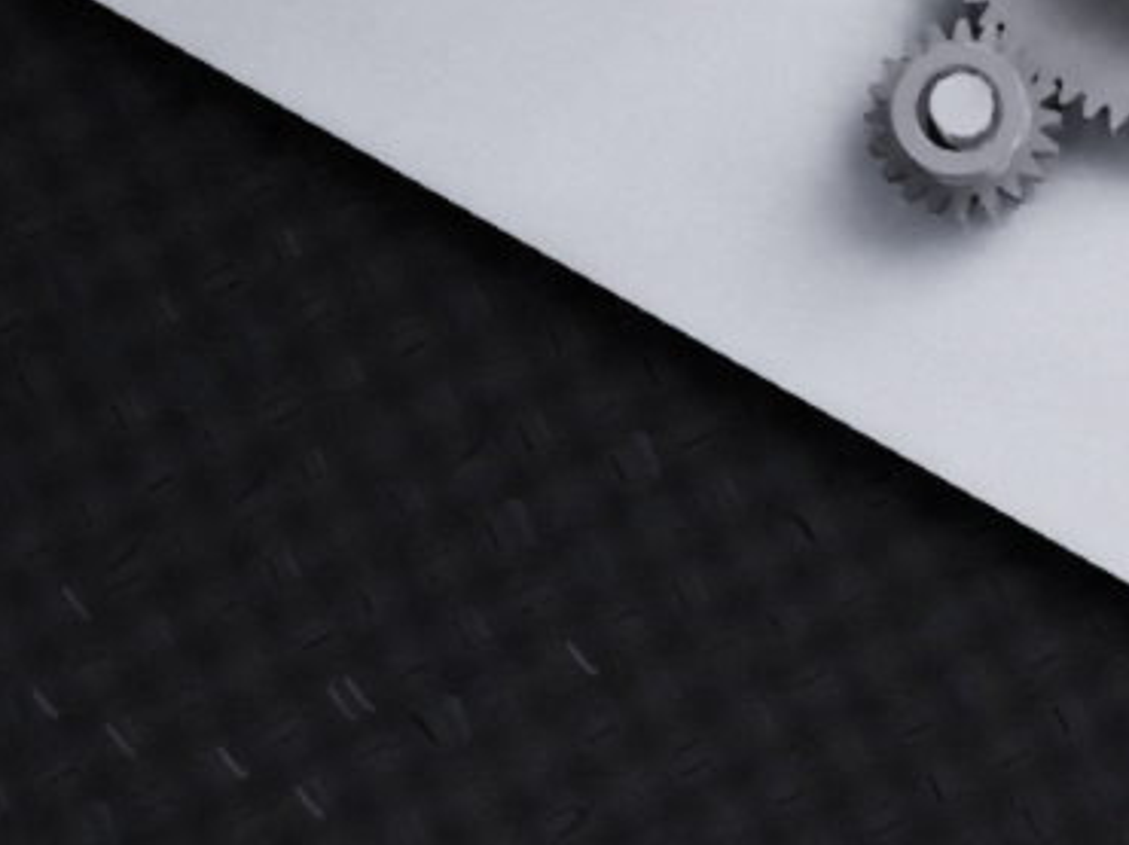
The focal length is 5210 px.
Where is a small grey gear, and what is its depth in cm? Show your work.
Position in the image: (944, 181)
Endpoints: (904, 179), (1023, 61)
Apparent span = sqrt((1023 - 904)**2 + (179 - 61)**2) = 168 px
Real span ~ 1.9 cm
Depth = focal length * real span / apparent span = 5210 * 1.9 / 168 = 58.9 cm
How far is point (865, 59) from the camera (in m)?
0.608
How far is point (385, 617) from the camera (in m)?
0.615
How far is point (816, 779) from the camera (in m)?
0.610
